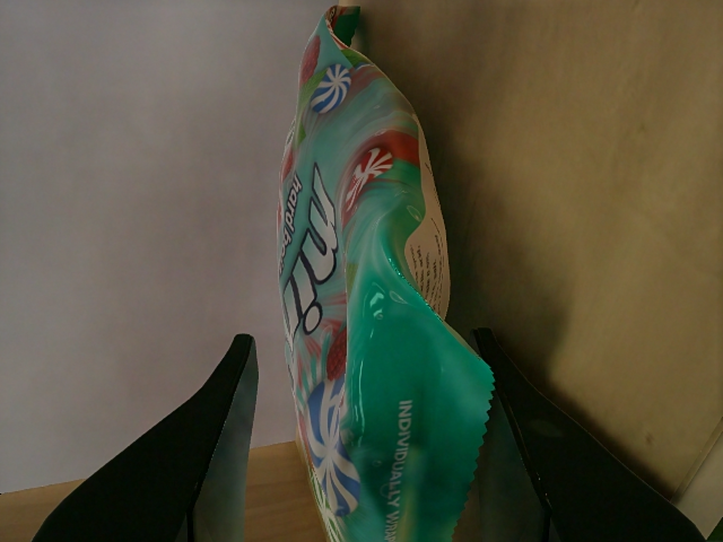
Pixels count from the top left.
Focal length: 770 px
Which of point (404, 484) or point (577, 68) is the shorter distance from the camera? Point (577, 68).
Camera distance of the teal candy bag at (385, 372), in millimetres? ~152 millimeters.
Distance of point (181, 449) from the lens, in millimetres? ~136 millimeters.
